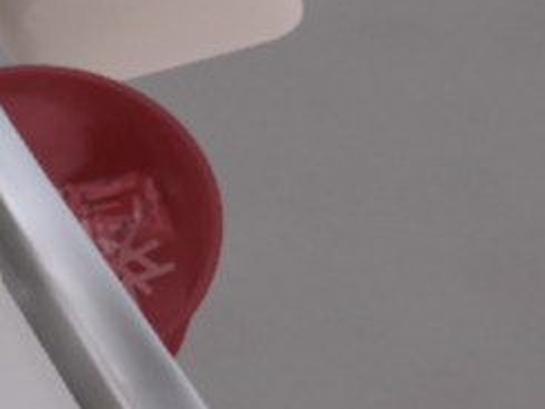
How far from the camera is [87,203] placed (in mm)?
1843

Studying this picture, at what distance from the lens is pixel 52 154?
72.59 inches

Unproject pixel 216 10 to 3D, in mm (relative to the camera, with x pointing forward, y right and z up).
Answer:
(2046, -74, 256)

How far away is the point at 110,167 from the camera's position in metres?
1.84

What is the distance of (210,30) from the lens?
2083 millimetres

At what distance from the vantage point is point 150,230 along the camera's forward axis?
72.05 inches

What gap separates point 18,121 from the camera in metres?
1.79

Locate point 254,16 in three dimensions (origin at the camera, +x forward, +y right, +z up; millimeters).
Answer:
(2113, -25, 255)

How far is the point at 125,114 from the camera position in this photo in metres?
1.76

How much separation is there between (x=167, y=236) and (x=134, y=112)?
16.7cm

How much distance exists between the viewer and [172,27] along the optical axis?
6.661 feet

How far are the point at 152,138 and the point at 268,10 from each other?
43.3 cm

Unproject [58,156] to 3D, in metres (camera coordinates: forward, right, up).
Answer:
(1.846, -0.256, 0.058)

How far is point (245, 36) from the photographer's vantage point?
2148 mm
